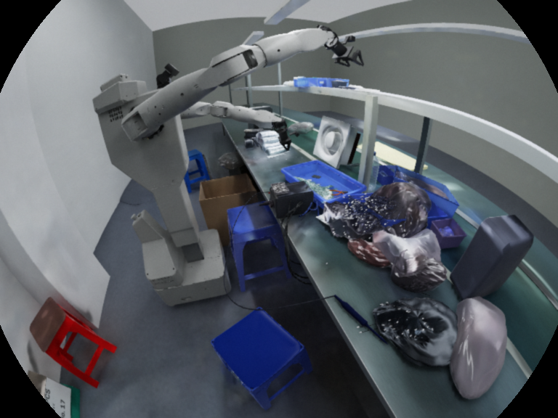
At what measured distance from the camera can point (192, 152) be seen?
8.444 ft

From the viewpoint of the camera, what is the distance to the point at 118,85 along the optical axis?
1.897 ft

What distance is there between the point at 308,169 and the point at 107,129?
1058 millimetres

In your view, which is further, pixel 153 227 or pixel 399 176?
pixel 153 227

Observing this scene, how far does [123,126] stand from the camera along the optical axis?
58.9cm

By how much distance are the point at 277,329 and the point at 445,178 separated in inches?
53.26

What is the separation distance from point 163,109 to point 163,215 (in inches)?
25.14

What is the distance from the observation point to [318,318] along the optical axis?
1162 mm

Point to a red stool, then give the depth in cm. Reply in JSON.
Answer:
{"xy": [78, 326], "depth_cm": 66.4}

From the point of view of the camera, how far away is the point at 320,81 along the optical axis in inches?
42.45

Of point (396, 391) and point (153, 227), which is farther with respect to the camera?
point (153, 227)

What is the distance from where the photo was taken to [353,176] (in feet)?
3.590

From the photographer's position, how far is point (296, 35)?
54.3 cm

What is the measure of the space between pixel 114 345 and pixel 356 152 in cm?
226.5

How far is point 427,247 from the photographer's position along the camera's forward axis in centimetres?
47.4

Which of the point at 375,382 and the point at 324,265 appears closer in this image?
the point at 375,382

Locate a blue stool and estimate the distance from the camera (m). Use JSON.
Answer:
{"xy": [272, 346], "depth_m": 0.631}

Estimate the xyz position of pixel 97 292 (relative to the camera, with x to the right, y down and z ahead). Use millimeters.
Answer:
(-1477, 684, 1142)

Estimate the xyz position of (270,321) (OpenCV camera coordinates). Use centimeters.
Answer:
(-3.2, 43.2, 71.6)
